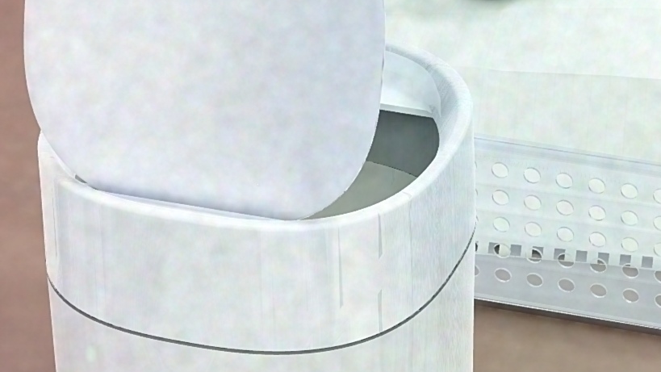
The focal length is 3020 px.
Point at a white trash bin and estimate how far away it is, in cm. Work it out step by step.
Pixel: (169, 14)
Edge pixels: (38, 153), (474, 153)
Size in pixels = 474 - 38 = 436 px
Real size ≈ 13.7 cm
Distance from the camera = focal length × real size / size in pixels = 3020 × 13.7 / 436 = 94.9 cm
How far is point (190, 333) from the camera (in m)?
0.931
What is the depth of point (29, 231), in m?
1.169
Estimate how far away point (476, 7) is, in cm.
118.5
